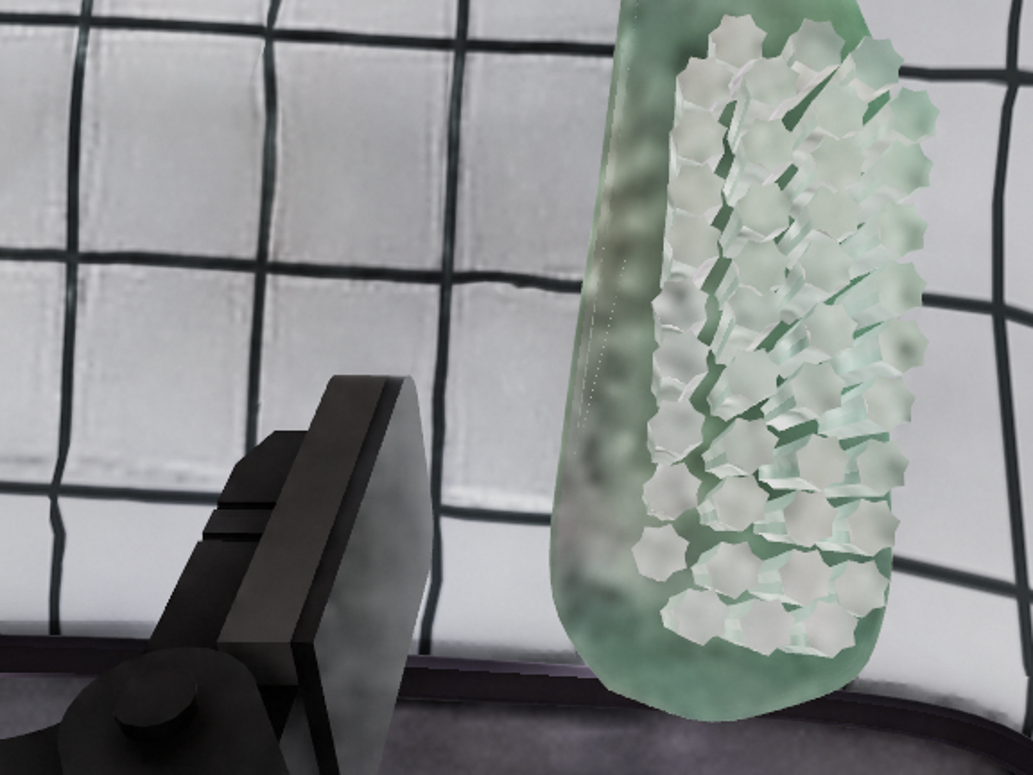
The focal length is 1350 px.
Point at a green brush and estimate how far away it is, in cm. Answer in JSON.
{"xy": [721, 253], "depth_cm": 13.7}
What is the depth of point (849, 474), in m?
0.127
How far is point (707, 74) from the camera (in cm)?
12.6
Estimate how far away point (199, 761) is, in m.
0.082
